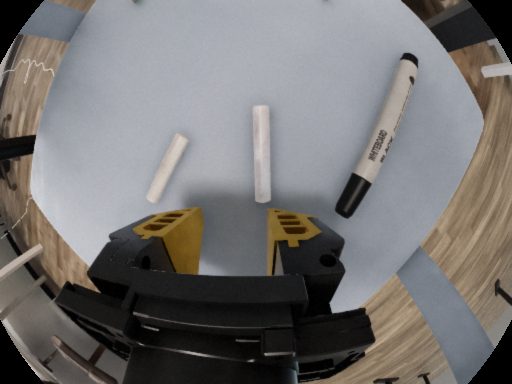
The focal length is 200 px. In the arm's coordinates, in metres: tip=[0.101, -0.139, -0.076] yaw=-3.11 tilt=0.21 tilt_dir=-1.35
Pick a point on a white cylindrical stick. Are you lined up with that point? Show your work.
White cylindrical stick: pixel (261, 152)
Going straight down, the gripper lands at: (236, 212)
Gap right in the image ≈ 0.018 m
Gap up in the image ≈ 0.043 m
Image right, in the arm's axes = (cos(yaw), sin(yaw)) = (cos(-3.11), sin(-3.11)) = (-1.000, -0.032)
Image up, in the arm's axes = (-sin(yaw), cos(yaw)) = (0.032, -1.000)
Move = gap right * image right + gap up * image up = 0.018 * (-1.000, -0.032) + 0.043 * (0.032, -1.000) = (-0.017, -0.044) m
Target = tip + move = (0.101, -0.139) + (-0.017, -0.044) = (0.084, -0.183) m
Distance to move = sqrt((-0.017)^2 + (-0.044)^2) = 0.047 m
Lined up (within 0.02 m)? 0.047 >= 0.02, so no
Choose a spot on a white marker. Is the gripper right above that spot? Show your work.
White marker: pixel (402, 93)
Going straight down, the gripper lands at: (236, 212)
Gap right in the image ≈ 0.117 m
Gap up in the image ≈ 0.092 m
Image right, in the arm's axes = (cos(yaw), sin(yaw)) = (cos(-3.11), sin(-3.11)) = (-1.000, -0.032)
Image up, in the arm's axes = (-sin(yaw), cos(yaw)) = (0.032, -1.000)
Move = gap right * image right + gap up * image up = 0.117 * (-1.000, -0.032) + 0.092 * (0.032, -1.000) = (-0.114, -0.096) m
Target = tip + move = (0.101, -0.139) + (-0.114, -0.096) = (-0.013, -0.235) m
Distance to move = sqrt((-0.114)^2 + (-0.096)^2) = 0.149 m
Lined up (within 0.02 m)? 0.149 >= 0.02, so no
